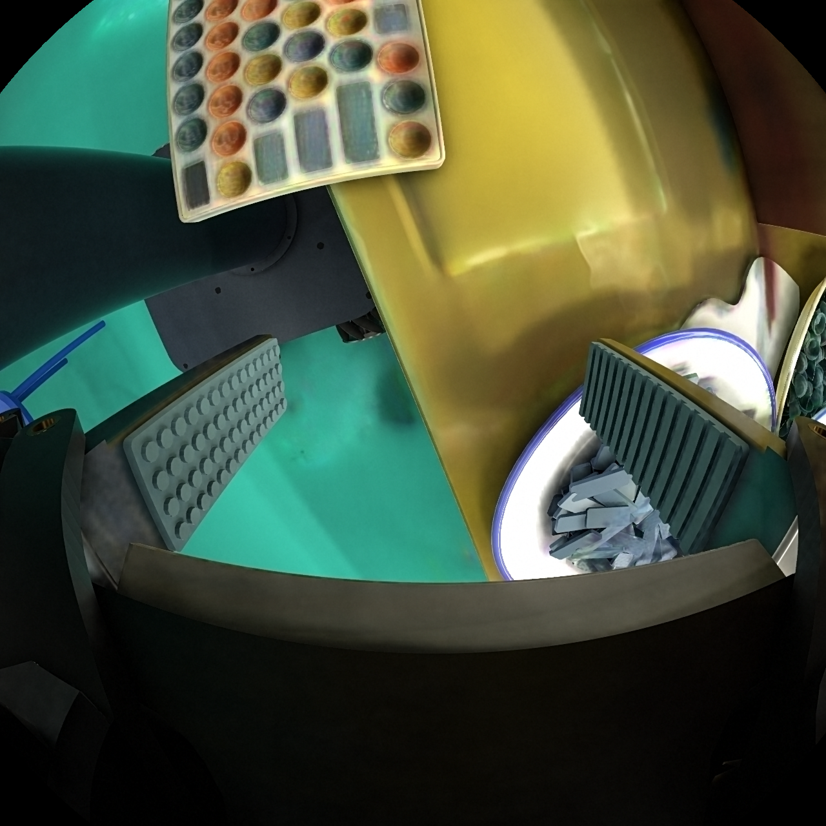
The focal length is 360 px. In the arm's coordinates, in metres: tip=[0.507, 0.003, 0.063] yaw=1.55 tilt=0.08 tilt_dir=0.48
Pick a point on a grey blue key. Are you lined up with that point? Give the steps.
Grey blue key: pixel (584, 487)
Going straight down, the gripper lands at: (427, 319)
Offset right in the picture ≈ 0.080 m
Offset up in the picture ≈ -0.074 m
Picture right, in the arm's axes = (cos(yaw), sin(yaw)) = (cos(1.55), sin(1.55)) = (0.021, 1.000)
Picture up, in the arm's axes = (-sin(yaw), cos(yaw)) = (-1.000, 0.021)
Move = offset right × picture right + offset up × picture up = 0.080 × (0.021, 1.000) + (-0.074) × (-1.000, 0.021) = (0.076, 0.078) m
Goal = tip + move = (0.507, 0.003) + (0.076, 0.078) = (0.583, 0.081) m
Length of the move = √(0.076² + 0.078²) = 0.109 m
Lined up (within 0.02 m)? 0.109 ≥ 0.02, so no
